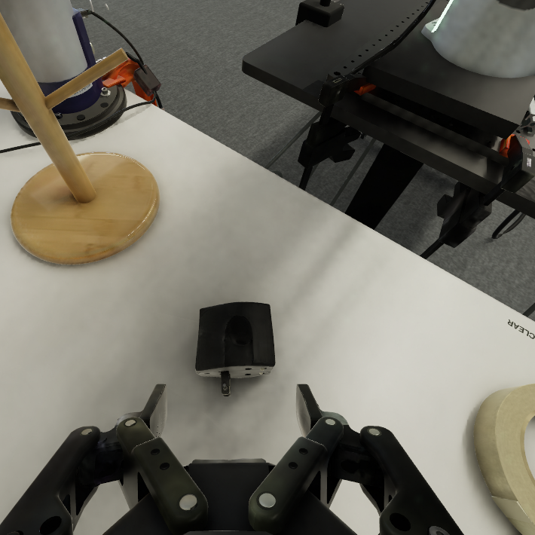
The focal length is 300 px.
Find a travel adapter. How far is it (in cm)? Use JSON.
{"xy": [225, 338], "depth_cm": 23.6}
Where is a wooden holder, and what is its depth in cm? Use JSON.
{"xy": [108, 213], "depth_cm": 34.0}
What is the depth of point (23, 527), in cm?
9.2
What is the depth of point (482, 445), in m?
0.237
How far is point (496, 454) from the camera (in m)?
0.223
